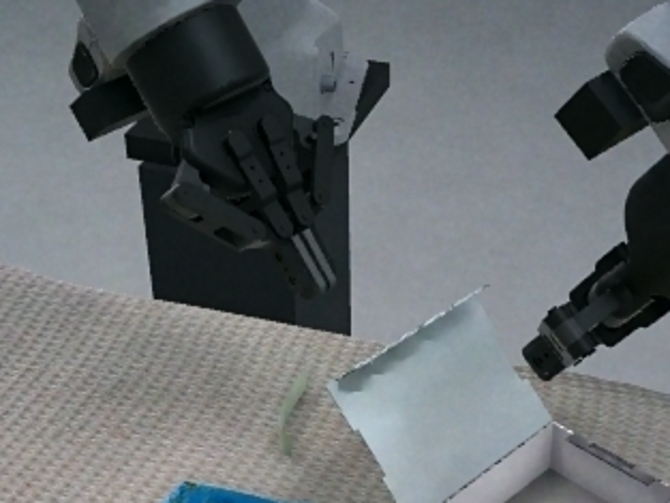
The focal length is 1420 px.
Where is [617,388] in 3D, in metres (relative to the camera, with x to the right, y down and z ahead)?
(0.190, 0.092, 0.947)

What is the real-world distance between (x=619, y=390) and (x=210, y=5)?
372 millimetres

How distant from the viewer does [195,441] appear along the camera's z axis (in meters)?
0.910

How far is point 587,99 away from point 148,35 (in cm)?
30.5

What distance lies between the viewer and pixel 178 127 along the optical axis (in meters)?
0.823

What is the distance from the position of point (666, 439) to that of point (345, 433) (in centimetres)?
20.6

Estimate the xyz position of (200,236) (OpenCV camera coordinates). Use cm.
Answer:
(-11.7, -1.3, 123.4)

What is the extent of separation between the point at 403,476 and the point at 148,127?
1.740ft

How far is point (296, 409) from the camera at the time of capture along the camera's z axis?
0.934m

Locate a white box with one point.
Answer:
(566, 493)

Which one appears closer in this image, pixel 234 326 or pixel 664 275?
pixel 664 275

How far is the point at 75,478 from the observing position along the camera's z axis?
882mm

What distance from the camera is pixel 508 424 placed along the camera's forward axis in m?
0.842

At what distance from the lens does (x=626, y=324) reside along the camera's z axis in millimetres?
669

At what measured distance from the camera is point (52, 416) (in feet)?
3.067

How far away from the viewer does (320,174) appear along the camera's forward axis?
0.861m
